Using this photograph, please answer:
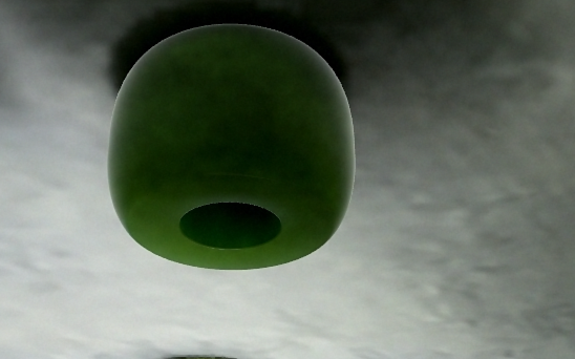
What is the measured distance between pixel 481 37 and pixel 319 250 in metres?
0.058

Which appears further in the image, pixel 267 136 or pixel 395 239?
pixel 395 239

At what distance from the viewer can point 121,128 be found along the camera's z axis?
0.103 meters

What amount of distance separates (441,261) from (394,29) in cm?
6.3

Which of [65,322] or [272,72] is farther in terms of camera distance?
[65,322]

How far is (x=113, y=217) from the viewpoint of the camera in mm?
147

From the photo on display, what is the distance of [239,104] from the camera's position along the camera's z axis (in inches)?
3.84

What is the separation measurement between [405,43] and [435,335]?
9.5 centimetres

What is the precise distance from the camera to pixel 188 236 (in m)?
0.109

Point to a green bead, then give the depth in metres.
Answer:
[273, 136], 0.097 metres

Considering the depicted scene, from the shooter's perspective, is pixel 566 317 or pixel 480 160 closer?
pixel 480 160

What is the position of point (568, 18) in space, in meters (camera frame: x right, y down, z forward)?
(0.031, -0.018, 0.107)

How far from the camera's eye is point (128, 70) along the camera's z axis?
4.48 inches

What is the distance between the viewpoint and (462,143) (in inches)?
5.08

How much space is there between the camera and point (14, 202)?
0.142 m

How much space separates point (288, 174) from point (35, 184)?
0.054 metres

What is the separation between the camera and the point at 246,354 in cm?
20.0

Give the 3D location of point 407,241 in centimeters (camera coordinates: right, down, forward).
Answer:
(1.9, 1.0, 15.5)
